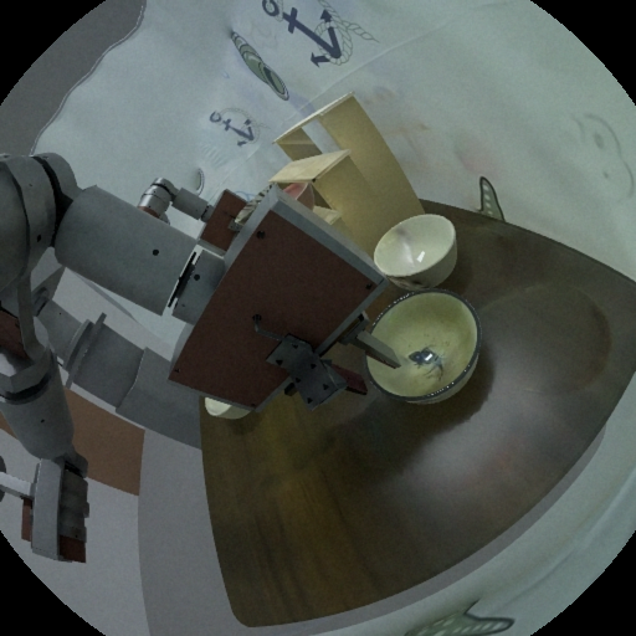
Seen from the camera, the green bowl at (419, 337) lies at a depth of 26.9 centimetres.
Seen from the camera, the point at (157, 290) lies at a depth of 12.1 centimetres.
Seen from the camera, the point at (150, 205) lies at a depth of 44.5 centimetres.
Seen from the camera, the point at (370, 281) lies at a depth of 15.0 centimetres.
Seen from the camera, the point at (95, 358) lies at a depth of 40.2 centimetres.
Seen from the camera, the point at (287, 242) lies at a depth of 12.5 centimetres.
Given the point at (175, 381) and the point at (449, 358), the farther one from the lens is the point at (449, 358).
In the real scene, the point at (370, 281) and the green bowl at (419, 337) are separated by 14.9 centimetres, point to point.
